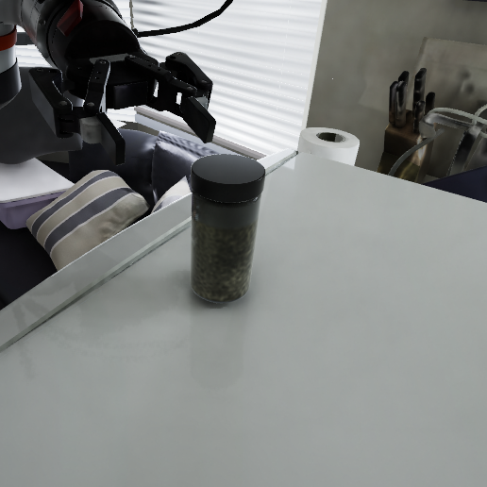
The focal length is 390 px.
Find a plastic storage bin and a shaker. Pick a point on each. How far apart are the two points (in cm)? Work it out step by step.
Plastic storage bin: at (15, 217), depth ≈ 166.6 cm
Shaker: at (228, 245), depth ≈ 23.9 cm
Difference across the image ≈ 83.2 cm
Depth difference = 166.6 - 23.9 = 142.7 cm
Total distance = √(difference across the image² + depth difference²) = √(83.2² + 142.7²) = 165.2 cm
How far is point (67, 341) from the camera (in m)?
0.237
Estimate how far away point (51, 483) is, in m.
0.172
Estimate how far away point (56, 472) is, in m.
0.176
